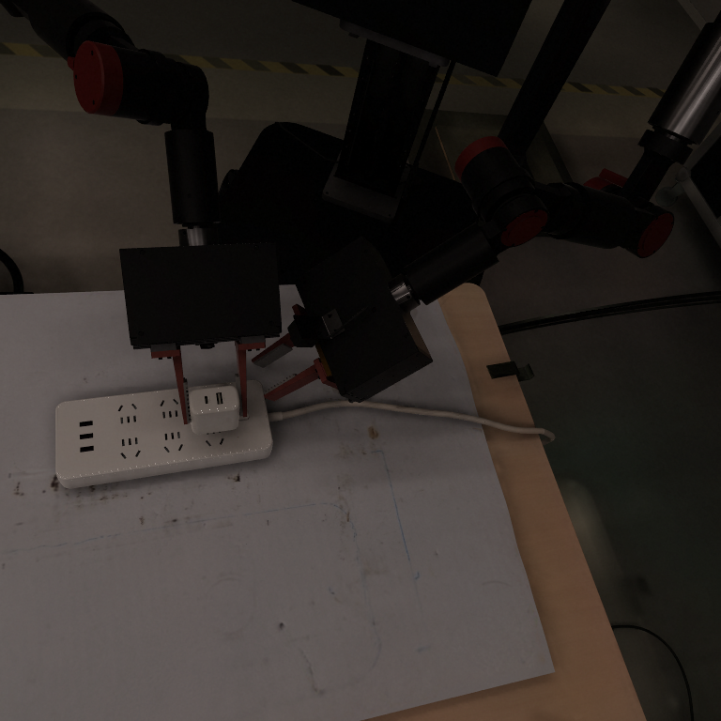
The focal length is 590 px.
Depth of the white usb wall charger at [212, 412] from the viewer in m?
0.568 m

how far away is the white power strip cord at [301, 409] from the camera in this shot
Answer in m.
0.680 m

Estimate the camera's range to pixel [370, 217]. Answer in m.
1.329 m

From the white power strip cord at [301, 409], how far is pixel [209, 84] in m?
1.624 m

pixel [209, 84] or pixel [632, 228] nearer to camera
Pixel [632, 228]

